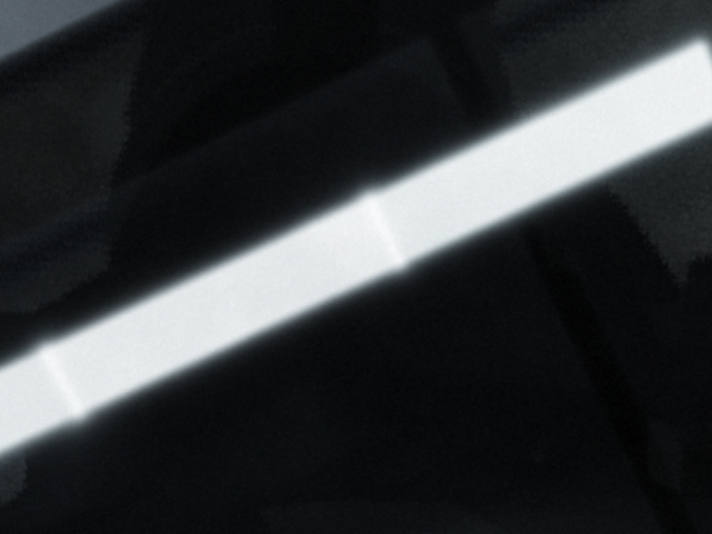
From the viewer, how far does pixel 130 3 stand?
0.401 feet

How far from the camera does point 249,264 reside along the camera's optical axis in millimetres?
128

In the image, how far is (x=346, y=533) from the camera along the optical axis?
135 mm

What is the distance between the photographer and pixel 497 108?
0.125m

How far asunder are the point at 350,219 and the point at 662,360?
3.3cm

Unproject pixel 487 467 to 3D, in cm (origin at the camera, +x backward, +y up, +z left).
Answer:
(-13.4, -1.9, -1.3)

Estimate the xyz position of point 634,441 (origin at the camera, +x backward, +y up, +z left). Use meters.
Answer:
(-0.133, -0.017, -0.027)

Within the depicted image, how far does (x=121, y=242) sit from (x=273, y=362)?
0.018 meters

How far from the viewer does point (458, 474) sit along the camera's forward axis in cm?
13.4

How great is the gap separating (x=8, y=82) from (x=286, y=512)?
1.87 inches

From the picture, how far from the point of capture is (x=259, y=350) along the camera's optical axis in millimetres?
130

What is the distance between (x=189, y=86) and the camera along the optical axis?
124 millimetres

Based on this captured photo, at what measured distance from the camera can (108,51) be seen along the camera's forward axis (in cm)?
12.3

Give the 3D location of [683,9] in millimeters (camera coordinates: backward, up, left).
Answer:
(-123, 23, -29)

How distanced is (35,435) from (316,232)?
0.107 ft

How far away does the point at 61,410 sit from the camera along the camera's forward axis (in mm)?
131
